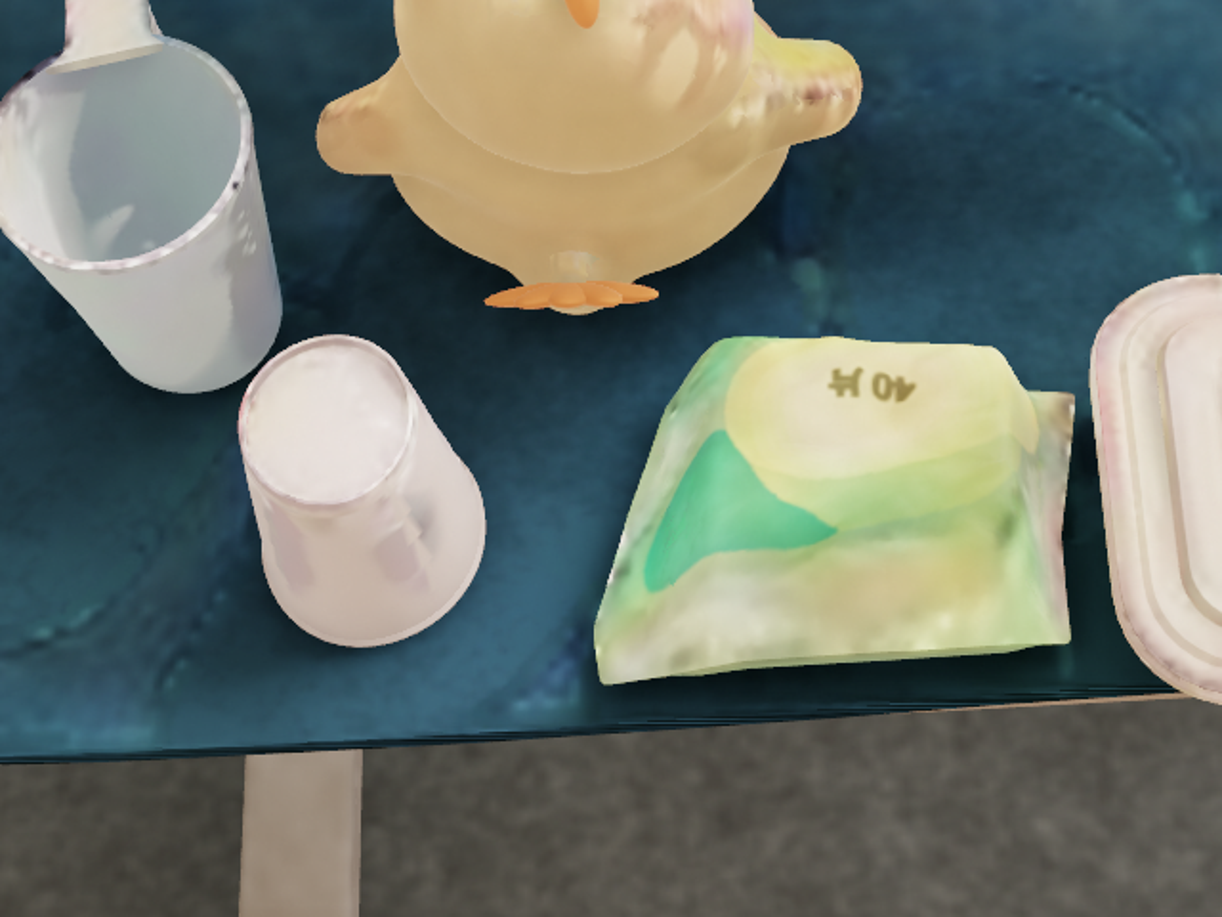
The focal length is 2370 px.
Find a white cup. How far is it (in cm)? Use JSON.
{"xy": [317, 463], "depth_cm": 67.0}
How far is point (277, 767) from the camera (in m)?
1.474
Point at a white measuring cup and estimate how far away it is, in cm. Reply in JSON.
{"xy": [140, 209], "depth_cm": 77.5}
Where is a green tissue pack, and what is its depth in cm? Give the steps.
Pixel: (839, 512)
Opposite edges: (630, 510), (1063, 510)
Apparent size = 1063 − 630 = 433 px
Physical size ≈ 13.2 cm
Distance from the camera = focal length × physical size / apparent size = 2370 × 13.2 / 433 = 72.2 cm
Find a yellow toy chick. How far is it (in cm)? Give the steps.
Pixel: (529, 178)
Opposite edges: (323, 157), (786, 157)
Apparent size = 786 − 323 = 463 px
Physical size ≈ 14.4 cm
Distance from the camera = focal length × physical size / apparent size = 2370 × 14.4 / 463 = 73.7 cm
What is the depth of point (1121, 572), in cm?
66.9
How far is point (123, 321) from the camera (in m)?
0.718
